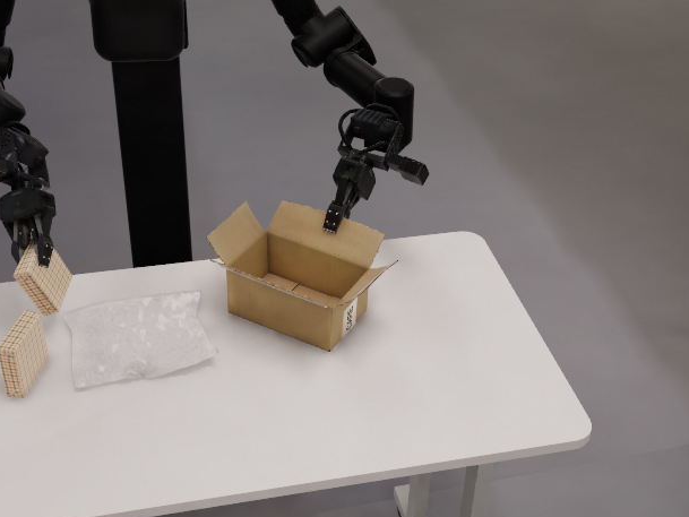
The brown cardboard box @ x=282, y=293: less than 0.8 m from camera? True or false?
False

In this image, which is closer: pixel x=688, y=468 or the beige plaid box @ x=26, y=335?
The beige plaid box @ x=26, y=335

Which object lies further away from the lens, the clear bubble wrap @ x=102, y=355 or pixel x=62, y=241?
Pixel x=62, y=241

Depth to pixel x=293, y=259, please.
1.97 m

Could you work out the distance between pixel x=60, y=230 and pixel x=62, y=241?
0.07 m

